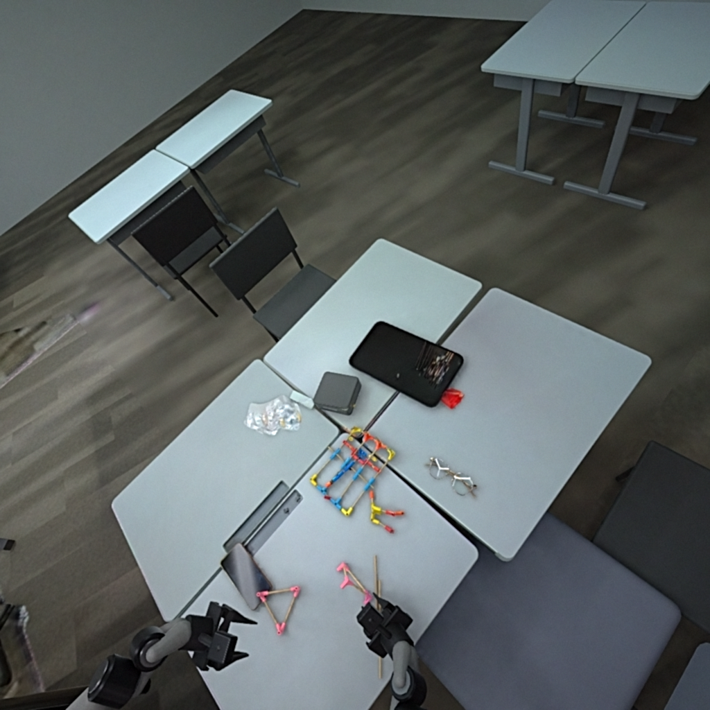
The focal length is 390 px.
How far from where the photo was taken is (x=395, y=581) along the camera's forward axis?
38.72 inches

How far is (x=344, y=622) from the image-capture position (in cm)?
96.8

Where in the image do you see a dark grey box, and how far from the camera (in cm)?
(346, 389), 124.0 cm

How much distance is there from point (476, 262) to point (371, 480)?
1.540 meters

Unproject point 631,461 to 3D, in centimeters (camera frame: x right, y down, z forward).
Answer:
(107.0, 41.1, 152.0)

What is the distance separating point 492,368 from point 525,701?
83.3 cm

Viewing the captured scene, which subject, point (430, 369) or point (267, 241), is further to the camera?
point (267, 241)

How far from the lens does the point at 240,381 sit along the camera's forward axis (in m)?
1.433

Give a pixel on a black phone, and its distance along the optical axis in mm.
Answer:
(250, 570), 1079 mm

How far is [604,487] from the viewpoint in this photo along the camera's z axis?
4.927 ft

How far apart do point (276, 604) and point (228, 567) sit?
176mm

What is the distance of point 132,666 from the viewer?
678 millimetres

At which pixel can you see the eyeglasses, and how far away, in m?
(460, 484), 1.046 m

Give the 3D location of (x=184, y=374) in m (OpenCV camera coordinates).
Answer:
(-1.027, 0.115, 2.366)

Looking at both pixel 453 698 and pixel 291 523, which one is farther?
pixel 453 698

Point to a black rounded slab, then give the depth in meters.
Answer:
(384,358), 1.307 meters

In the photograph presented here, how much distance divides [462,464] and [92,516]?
197.8cm

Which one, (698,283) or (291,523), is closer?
(291,523)

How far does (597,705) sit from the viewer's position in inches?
36.01

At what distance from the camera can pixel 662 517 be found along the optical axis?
3.622 feet

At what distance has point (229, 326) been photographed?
2467 mm

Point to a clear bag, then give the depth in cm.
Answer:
(257, 414), 133.2 cm
